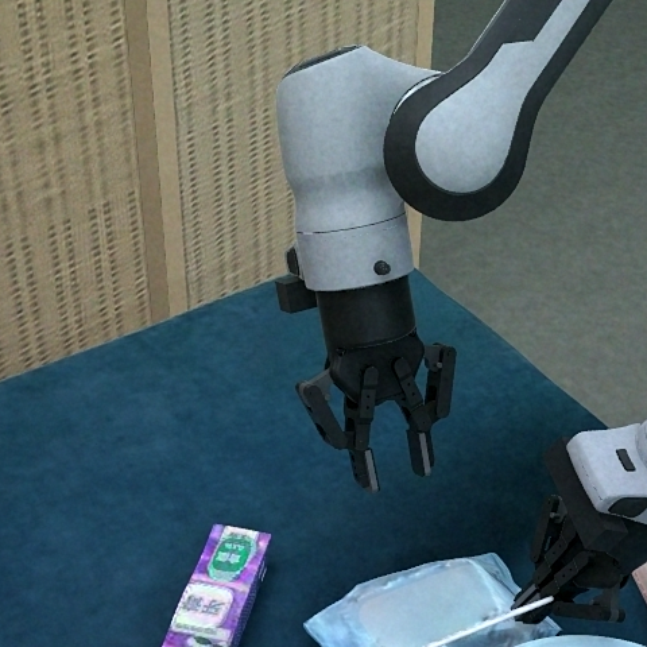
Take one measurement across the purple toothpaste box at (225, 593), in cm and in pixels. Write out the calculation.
Real span ~ 6.0 cm
Edges: (190, 580), (253, 604)
Span in pixels = sqrt((253 - 190)**2 + (604 - 580)**2) = 67 px
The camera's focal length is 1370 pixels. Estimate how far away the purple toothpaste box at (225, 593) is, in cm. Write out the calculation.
Distance from the camera = focal length * real span / span in pixels = 1370 * 6.0 / 67 = 122.7 cm
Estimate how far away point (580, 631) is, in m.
1.21
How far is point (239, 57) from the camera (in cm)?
193.6
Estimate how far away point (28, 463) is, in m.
1.35
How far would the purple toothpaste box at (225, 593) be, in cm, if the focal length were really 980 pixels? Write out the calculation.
Distance from the camera = focal length * real span / span in pixels = 980 * 6.0 / 67 = 87.8 cm
